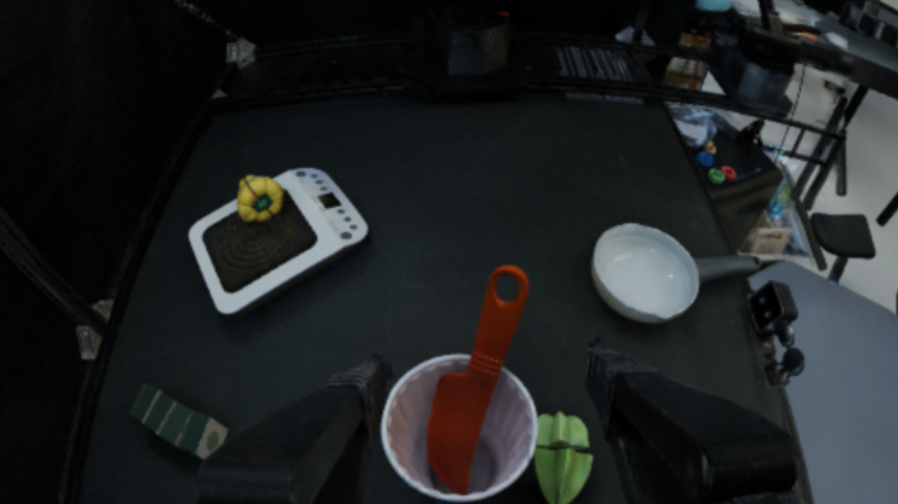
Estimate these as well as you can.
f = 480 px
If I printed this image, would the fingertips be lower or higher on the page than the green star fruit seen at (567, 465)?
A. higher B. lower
A
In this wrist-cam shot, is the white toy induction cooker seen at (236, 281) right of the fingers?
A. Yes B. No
B
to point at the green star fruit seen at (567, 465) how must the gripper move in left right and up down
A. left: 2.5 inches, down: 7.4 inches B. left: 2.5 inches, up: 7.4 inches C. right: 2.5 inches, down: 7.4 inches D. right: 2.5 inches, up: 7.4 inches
C
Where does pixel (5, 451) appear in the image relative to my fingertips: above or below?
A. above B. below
B
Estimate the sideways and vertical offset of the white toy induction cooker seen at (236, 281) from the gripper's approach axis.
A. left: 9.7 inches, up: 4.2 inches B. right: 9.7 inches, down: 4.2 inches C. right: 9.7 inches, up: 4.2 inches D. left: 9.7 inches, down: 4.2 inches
D
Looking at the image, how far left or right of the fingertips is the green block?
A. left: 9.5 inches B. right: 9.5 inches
A
